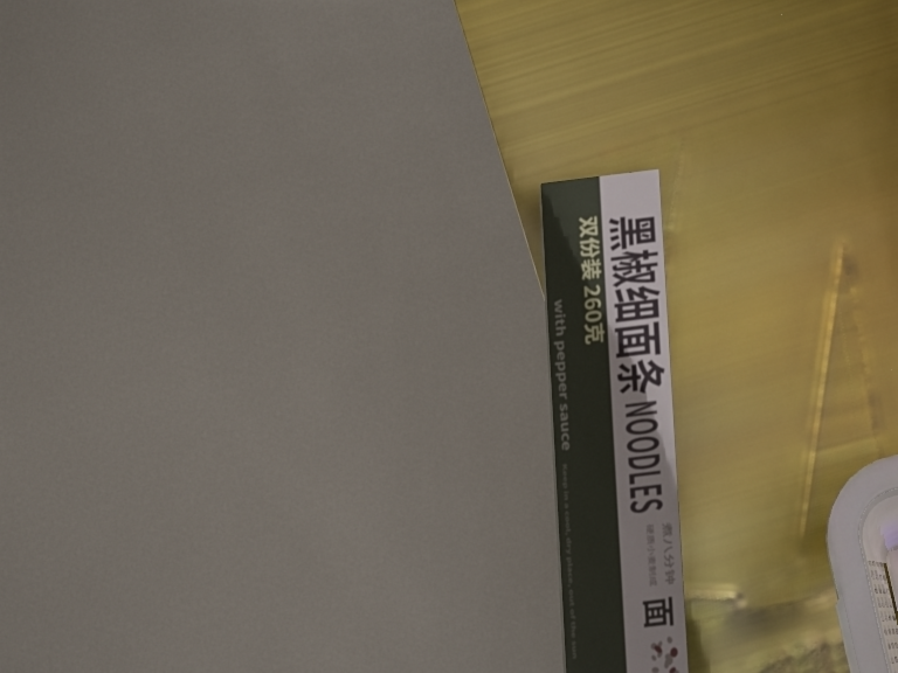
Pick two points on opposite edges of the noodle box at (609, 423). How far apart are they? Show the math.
True size ~ 6.2 cm
Edge pixels: (550, 427), (673, 420)
Size in pixels = sqrt((673 - 550)**2 + (427 - 420)**2) = 123 px
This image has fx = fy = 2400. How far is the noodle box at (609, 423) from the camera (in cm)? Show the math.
Distance from the camera = focal length * true size / size in pixels = 2400 * 6.2 / 123 = 121.0 cm
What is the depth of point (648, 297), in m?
1.224
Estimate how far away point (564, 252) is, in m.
1.229
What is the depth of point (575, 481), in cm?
120.9
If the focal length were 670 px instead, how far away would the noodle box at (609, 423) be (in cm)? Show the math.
Distance from the camera = focal length * true size / size in pixels = 670 * 6.2 / 123 = 33.8 cm
